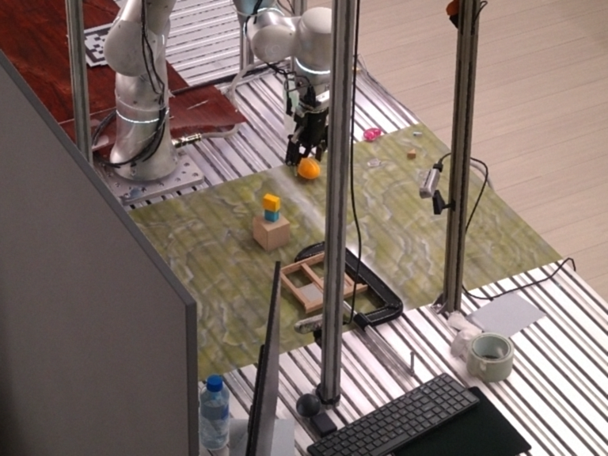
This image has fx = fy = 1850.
Taking depth into account, point (x=249, y=195) and the black keyboard at (x=388, y=435) are 2.9 feet apart.
Between the computer screen at (x=265, y=384) and the wooden sliding window at (x=309, y=291), the one that comes first in depth is the computer screen.
Measured in 3D, the distance from the computer screen at (x=265, y=384) to point (x=324, y=357) is 1.7 feet.
The crumpled tissue at (x=465, y=332) appears at a camera distance of 13.0 feet.
For point (x=70, y=150) versus the black keyboard at (x=388, y=435), the deeper object is the black keyboard at (x=388, y=435).
The actual distance between the wooden sliding window at (x=309, y=291) and the note paper at (x=489, y=318) is close to 1.3 feet.
